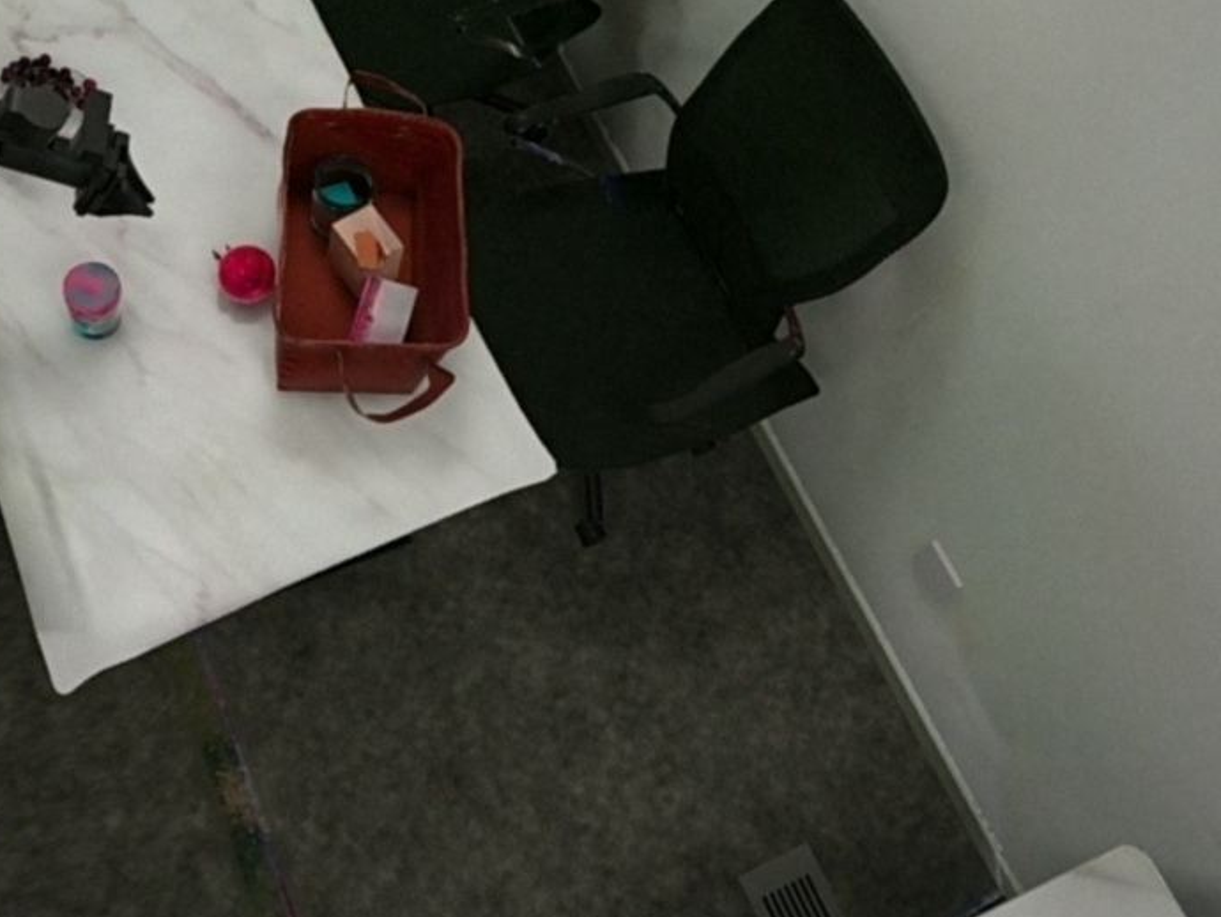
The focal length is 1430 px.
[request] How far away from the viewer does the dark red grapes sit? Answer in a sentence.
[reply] The dark red grapes appears at a camera distance of 2.06 m.
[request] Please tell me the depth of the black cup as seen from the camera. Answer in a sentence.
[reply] The camera sees the black cup at a depth of 2.05 m.
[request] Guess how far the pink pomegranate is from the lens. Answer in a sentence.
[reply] The depth of the pink pomegranate is 1.94 m.
